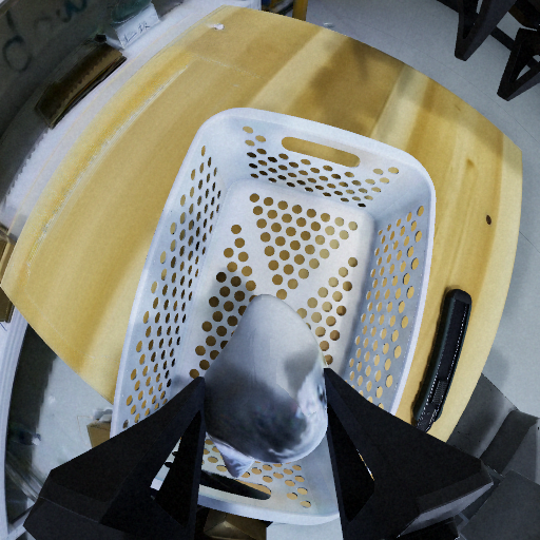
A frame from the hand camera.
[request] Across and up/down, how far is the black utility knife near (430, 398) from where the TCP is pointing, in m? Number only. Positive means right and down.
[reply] [0.166, 0.113]
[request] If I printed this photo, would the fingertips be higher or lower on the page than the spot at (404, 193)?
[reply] lower
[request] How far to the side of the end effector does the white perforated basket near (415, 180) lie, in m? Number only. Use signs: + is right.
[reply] 0.115
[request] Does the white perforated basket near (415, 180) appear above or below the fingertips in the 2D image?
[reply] above
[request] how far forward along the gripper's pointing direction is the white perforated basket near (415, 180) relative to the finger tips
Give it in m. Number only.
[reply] 0.105
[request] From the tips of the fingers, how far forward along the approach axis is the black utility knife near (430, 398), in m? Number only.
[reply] 0.069
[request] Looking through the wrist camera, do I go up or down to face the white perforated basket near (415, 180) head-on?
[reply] up
